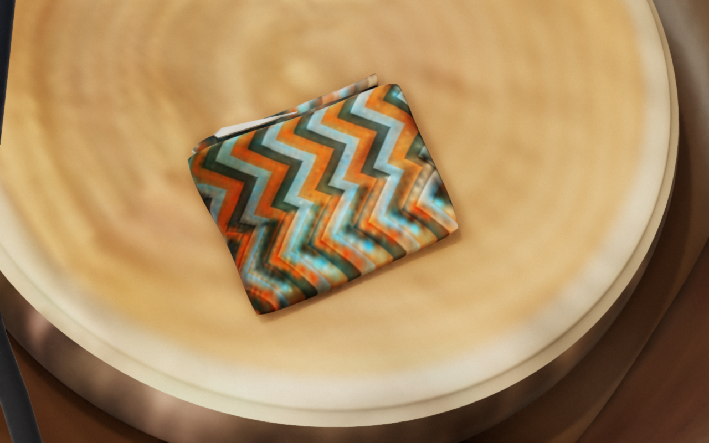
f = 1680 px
camera to the zigzag patterned pouch at x=377, y=207 distance pls
Tell me briefly.
Around 73.5 cm.
is the camera less than 30 cm away from the surface at x=6, y=427
True or false?
False
camera to the surface at x=401, y=104 distance pls
Tell me briefly.
Roughly 75.7 cm.
Would you say the surface at x=203, y=281 lies more than 35 cm from where the camera is? True or false?
True
Find the distance between the surface at x=595, y=295 and the camera. Answer in a sentence.
It's about 75.5 cm away.
Quick sanity check: the surface at x=190, y=407 more than 100 cm out from the camera? True or false?
False
